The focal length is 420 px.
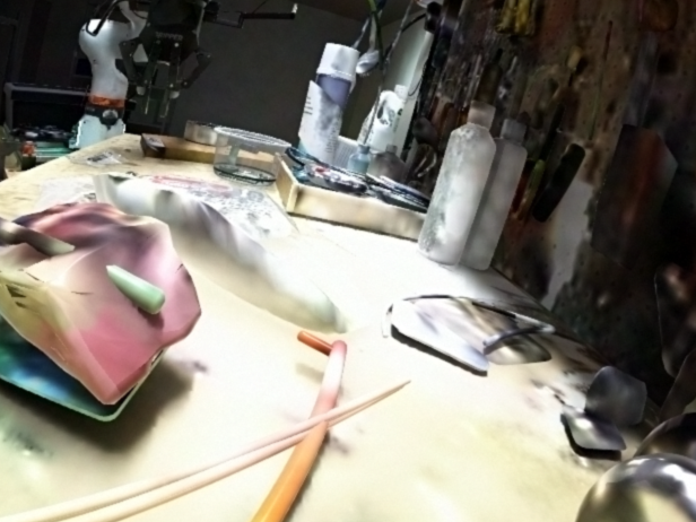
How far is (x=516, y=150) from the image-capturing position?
44.0 centimetres

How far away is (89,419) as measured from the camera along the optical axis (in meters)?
0.12

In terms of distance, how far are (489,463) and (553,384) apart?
12.1 centimetres

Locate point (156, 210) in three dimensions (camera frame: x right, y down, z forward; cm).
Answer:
(-10.2, -2.8, 20.7)

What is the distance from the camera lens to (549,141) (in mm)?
466

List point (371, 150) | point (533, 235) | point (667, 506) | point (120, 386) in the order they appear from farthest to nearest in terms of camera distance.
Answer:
point (371, 150), point (533, 235), point (120, 386), point (667, 506)

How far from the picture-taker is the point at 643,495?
0.08 meters

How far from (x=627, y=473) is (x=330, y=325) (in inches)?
6.49

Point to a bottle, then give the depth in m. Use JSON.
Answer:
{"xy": [440, 240], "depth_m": 0.454}

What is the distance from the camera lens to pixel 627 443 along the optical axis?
8.22 inches

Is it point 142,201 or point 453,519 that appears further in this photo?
point 142,201

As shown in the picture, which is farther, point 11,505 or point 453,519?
point 453,519

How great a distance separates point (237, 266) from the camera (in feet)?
0.69

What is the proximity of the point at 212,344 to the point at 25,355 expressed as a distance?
3.67 inches

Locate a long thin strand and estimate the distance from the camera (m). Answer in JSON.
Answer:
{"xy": [180, 481], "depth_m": 0.094}

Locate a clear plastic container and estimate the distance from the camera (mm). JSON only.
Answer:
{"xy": [237, 150], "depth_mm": 546}

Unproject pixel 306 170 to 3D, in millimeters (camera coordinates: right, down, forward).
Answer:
(-54, -121, 549)

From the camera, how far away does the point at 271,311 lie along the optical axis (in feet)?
0.76

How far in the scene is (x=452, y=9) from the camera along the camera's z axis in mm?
766

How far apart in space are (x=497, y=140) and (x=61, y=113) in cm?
133.3
